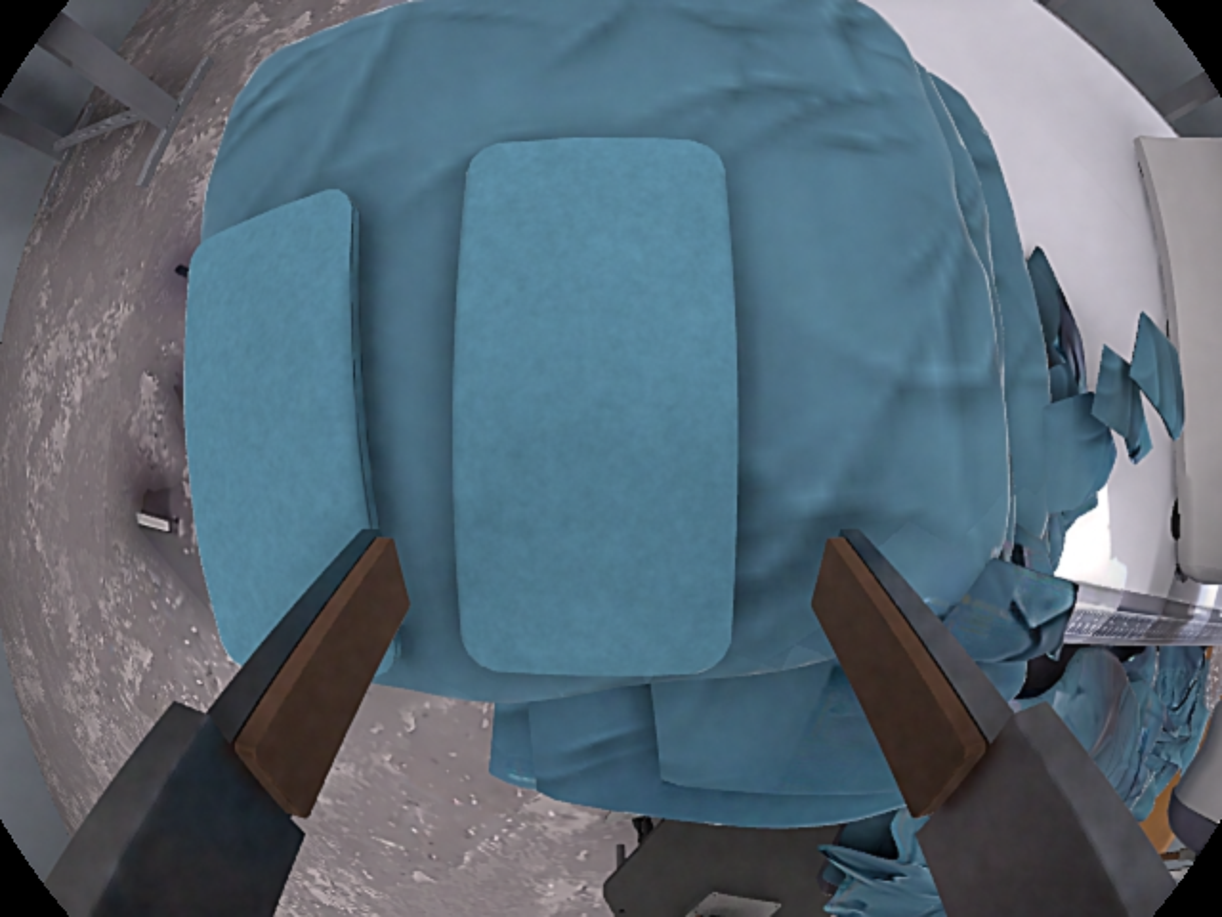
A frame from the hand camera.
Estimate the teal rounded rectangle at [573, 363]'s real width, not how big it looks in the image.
0.057 meters

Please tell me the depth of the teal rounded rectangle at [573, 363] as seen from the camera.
The camera is 0.094 meters from the teal rounded rectangle at [573, 363].

